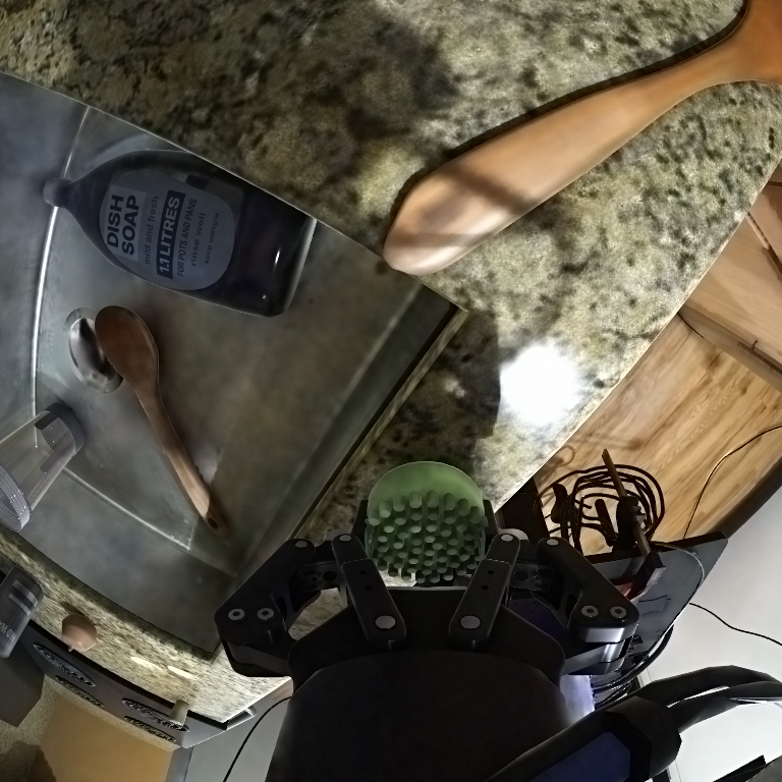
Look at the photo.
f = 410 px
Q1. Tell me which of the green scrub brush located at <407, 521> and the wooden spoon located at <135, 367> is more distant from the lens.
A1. the wooden spoon

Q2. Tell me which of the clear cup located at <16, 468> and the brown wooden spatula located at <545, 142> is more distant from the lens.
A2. the clear cup

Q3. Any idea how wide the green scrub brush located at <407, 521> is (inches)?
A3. 2.1 in

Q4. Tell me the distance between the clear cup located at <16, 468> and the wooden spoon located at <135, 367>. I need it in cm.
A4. 19.4 cm

